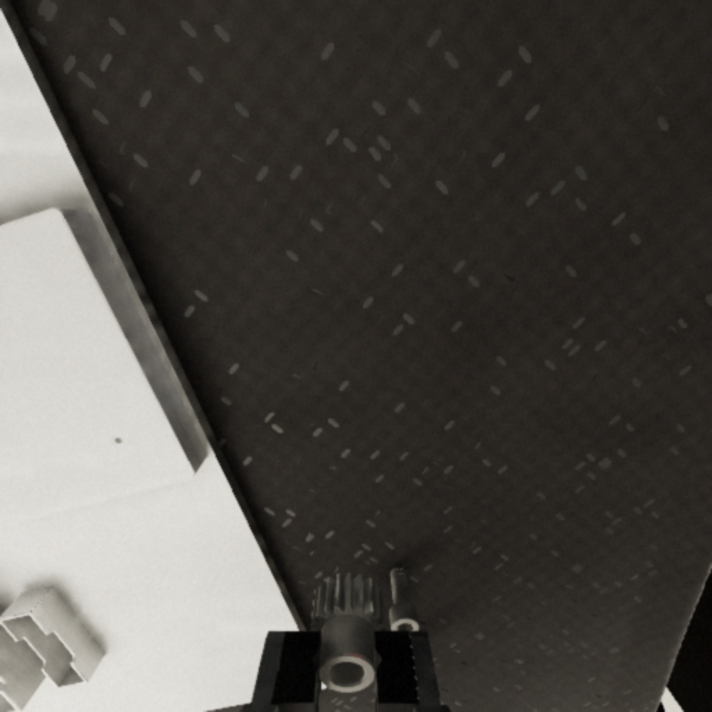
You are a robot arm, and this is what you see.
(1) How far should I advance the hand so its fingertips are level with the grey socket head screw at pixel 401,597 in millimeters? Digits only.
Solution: 52
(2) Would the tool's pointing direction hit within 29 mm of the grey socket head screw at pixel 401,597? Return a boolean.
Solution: False
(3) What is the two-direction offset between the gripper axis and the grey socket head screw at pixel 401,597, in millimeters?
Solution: 24 to the right, 54 down
